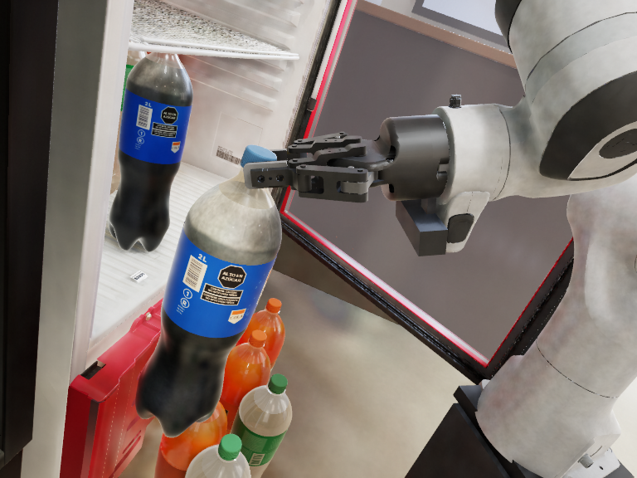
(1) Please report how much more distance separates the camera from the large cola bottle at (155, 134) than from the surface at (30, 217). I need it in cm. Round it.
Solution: 29 centimetres
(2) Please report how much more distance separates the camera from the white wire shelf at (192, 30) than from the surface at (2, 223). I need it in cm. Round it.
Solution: 35 centimetres
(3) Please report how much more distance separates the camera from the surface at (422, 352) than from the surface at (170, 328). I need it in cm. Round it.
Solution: 110 centimetres
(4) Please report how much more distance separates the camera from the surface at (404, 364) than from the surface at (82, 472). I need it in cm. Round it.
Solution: 85 centimetres
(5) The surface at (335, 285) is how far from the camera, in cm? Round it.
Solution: 163 centimetres
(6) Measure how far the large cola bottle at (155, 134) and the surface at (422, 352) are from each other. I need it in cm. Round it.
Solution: 123 centimetres
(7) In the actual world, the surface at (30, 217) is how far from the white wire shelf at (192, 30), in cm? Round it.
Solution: 45 centimetres
